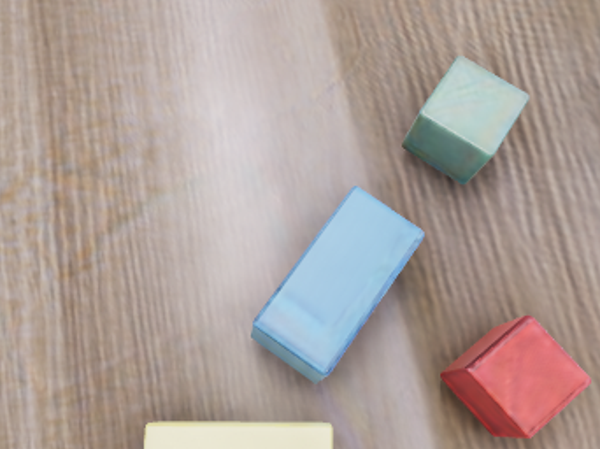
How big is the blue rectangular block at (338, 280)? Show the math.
Physical size ~ 6.3 cm
Edge pixels: (282, 359), (390, 208)
Size in the image = sqrt((390 - 282)**2 + (359 - 208)**2) = 186 px
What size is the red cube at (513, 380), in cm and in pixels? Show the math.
Physical size ~ 3.9 cm
Edge pixels: (474, 415), (556, 342)
Size in the image = sqrt((556 - 474)**2 + (415 - 342)**2) = 110 px
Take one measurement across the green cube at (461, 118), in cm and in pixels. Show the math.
Physical size ~ 3.0 cm
Edge pixels: (428, 98), (501, 143)
Size in the image = sqrt((501 - 428)**2 + (143 - 98)**2) = 86 px
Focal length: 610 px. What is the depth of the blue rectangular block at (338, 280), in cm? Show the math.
Depth = focal length * physical size / size in the image = 610 * 6.3 / 186 = 20.7 cm
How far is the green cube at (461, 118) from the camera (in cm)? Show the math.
Depth = focal length * physical size / size in the image = 610 * 3.0 / 86 = 21.3 cm
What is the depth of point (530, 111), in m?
0.251
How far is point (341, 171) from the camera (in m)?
0.245
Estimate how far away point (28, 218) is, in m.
0.240
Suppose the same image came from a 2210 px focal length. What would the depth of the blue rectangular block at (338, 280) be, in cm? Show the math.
Depth = focal length * physical size / size in the image = 2210 * 6.3 / 186 = 74.9 cm
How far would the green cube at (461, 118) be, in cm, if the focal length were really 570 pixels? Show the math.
Depth = focal length * physical size / size in the image = 570 * 3.0 / 86 = 19.9 cm
